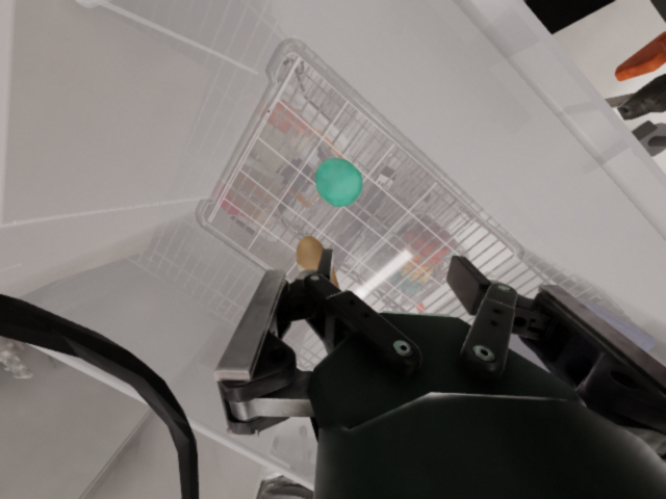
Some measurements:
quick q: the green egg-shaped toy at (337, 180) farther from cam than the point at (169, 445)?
no
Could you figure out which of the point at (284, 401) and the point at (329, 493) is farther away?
The point at (284, 401) sits farther back.
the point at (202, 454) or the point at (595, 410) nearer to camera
the point at (595, 410)
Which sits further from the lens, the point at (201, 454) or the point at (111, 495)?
The point at (201, 454), I'd say.
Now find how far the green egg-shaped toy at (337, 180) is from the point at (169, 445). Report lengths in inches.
It's about 40.5 inches.
